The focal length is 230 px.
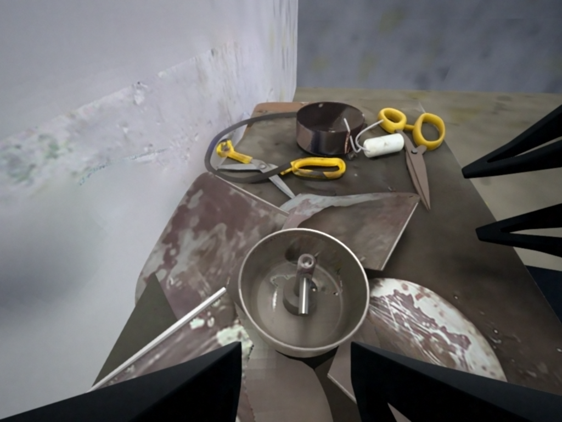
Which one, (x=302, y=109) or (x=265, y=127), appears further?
(x=265, y=127)

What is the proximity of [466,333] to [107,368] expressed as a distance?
275 millimetres

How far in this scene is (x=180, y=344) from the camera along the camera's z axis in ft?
0.433

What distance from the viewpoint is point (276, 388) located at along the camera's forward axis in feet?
0.490

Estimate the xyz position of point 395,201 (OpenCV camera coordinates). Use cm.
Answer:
(11.8, -0.9, 24.0)

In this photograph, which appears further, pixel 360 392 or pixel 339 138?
pixel 339 138

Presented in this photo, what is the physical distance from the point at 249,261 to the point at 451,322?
173 millimetres

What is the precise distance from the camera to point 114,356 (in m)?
0.177

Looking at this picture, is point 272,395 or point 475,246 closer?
point 272,395

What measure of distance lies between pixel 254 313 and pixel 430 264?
0.592 ft

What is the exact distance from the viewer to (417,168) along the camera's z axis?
32.7 cm

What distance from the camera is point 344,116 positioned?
0.405 metres

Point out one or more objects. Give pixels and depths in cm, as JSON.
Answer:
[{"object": "white capacitor", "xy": [383, 145], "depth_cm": 34.6}, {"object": "dark cable", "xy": [244, 181], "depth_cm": 32.0}, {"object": "yellow handled shears", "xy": [418, 162], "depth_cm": 33.6}]

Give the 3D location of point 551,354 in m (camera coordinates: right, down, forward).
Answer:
(0.207, 0.110, 0.180)

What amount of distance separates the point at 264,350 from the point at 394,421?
10.6cm

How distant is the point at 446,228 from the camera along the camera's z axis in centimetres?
26.4

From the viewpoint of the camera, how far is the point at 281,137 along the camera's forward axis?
16.11 inches

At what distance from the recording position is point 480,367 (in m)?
0.170
